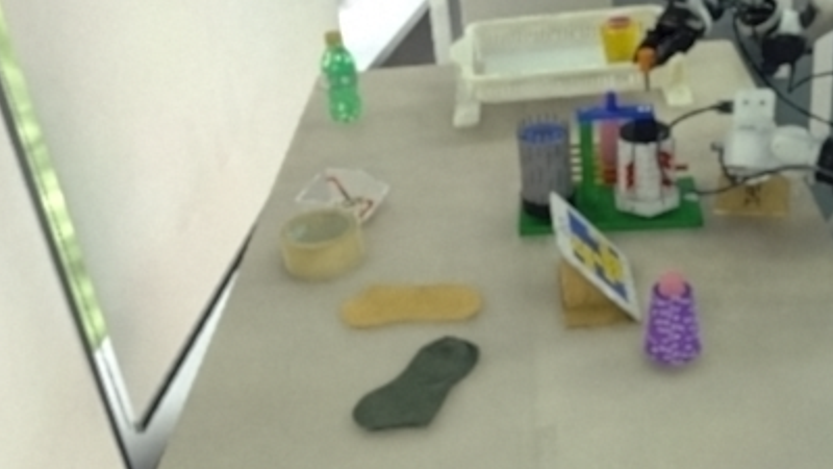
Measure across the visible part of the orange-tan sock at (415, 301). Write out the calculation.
Actual span ≈ 17.7 cm
Edge pixels: (341, 308), (480, 296)
Span in pixels = √((480 - 341)² + (308 - 296)²) = 140 px
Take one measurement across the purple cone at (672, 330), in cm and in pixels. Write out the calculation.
Actual span ≈ 10.5 cm
Edge pixels: (672, 270), (672, 364)
Span in pixels = 364 - 270 = 94 px
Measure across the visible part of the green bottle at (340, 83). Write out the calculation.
Actual span ≈ 13.6 cm
Edge pixels: (335, 46), (346, 122)
Span in pixels = √((346 - 335)² + (122 - 46)²) = 77 px
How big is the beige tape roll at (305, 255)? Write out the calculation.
Actual span ≈ 10.5 cm
Edge pixels: (283, 250), (359, 235)
Span in pixels = √((359 - 283)² + (250 - 235)²) = 77 px
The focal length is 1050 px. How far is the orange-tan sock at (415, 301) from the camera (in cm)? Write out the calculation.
Distance from the camera = focal length · actual span / span in pixels = 1050 · 17.7 / 140 = 132.8 cm
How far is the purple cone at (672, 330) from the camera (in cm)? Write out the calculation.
Distance from the camera = focal length · actual span / span in pixels = 1050 · 10.5 / 94 = 117.3 cm
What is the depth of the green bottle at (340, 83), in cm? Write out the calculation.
Distance from the camera = focal length · actual span / span in pixels = 1050 · 13.6 / 77 = 185.5 cm
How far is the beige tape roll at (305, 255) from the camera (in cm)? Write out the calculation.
Distance from the camera = focal length · actual span / span in pixels = 1050 · 10.5 / 77 = 143.2 cm
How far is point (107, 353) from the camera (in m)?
1.879
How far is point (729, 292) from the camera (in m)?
1.280
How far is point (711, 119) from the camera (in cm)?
170.8
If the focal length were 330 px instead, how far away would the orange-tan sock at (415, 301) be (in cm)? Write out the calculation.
Distance from the camera = focal length · actual span / span in pixels = 330 · 17.7 / 140 = 41.7 cm
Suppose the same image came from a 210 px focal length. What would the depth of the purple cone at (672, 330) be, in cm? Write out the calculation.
Distance from the camera = focal length · actual span / span in pixels = 210 · 10.5 / 94 = 23.5 cm
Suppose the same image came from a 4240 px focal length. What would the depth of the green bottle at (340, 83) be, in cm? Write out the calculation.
Distance from the camera = focal length · actual span / span in pixels = 4240 · 13.6 / 77 = 748.9 cm
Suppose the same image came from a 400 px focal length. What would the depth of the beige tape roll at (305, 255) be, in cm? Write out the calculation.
Distance from the camera = focal length · actual span / span in pixels = 400 · 10.5 / 77 = 54.5 cm
